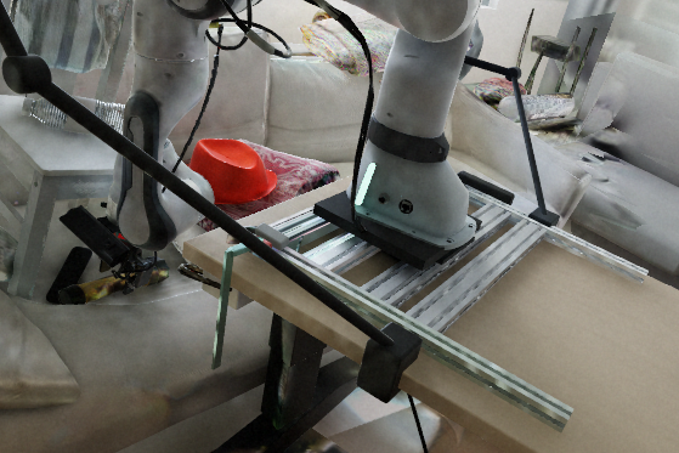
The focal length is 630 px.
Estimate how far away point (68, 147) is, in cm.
115.0
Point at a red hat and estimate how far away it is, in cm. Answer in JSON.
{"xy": [235, 174], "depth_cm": 144.8}
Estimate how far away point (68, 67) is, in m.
1.211
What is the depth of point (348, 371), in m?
1.569
